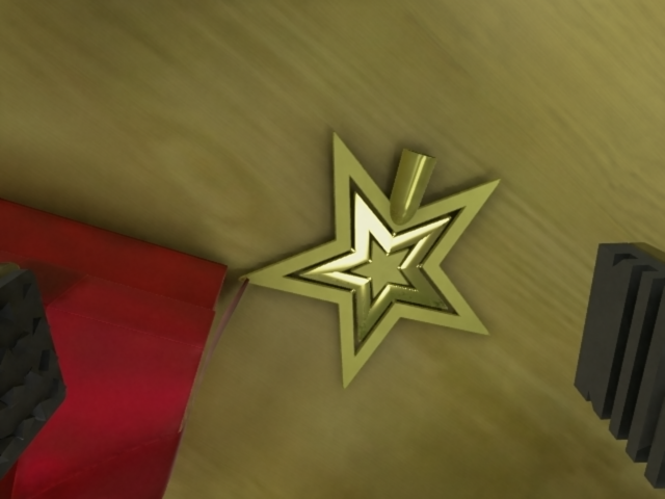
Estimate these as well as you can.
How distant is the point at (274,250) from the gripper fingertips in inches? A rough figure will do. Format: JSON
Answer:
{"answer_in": 8}
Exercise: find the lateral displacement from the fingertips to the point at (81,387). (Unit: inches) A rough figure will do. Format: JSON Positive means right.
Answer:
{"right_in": -3}
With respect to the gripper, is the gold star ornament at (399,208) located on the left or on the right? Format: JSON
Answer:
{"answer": "right"}
